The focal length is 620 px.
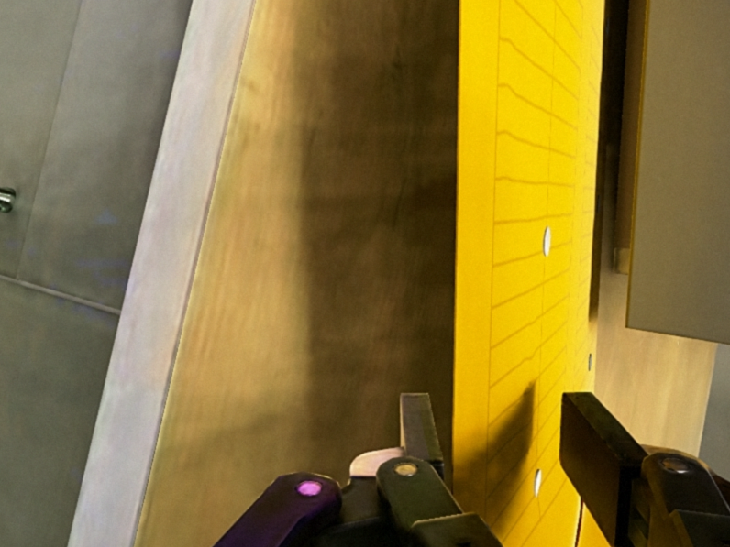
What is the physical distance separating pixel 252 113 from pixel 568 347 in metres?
0.141

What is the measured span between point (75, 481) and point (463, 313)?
0.155 m

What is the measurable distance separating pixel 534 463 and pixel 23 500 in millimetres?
184

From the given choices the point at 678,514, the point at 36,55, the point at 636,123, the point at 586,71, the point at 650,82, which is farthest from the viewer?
the point at 636,123

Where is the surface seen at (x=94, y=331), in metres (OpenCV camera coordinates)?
(-0.096, 0.021, 0.216)

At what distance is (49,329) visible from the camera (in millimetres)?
237

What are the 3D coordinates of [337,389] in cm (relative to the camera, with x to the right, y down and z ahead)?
(-0.9, 3.7, 19.2)

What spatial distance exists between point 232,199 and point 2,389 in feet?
0.555

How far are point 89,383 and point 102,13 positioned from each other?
154mm

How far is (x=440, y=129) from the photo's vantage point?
0.719 ft

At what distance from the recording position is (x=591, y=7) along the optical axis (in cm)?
21.7

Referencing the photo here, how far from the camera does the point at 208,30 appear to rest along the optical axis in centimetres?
16.3

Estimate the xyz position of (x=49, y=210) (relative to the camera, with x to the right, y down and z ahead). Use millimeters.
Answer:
(-131, -26, 254)

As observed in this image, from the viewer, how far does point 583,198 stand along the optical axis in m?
0.233

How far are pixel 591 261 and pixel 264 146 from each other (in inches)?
6.71

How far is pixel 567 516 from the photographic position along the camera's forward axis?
0.216 metres

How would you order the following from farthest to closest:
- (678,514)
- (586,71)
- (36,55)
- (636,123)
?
(636,123) → (36,55) → (586,71) → (678,514)

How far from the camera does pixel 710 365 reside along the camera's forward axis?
0.624 metres

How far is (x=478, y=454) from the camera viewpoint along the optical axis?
138 mm

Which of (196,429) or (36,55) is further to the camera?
(36,55)

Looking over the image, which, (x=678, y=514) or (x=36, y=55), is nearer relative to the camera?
(x=678, y=514)

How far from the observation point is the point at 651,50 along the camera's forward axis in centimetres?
23.6

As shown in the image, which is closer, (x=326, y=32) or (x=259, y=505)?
(x=259, y=505)
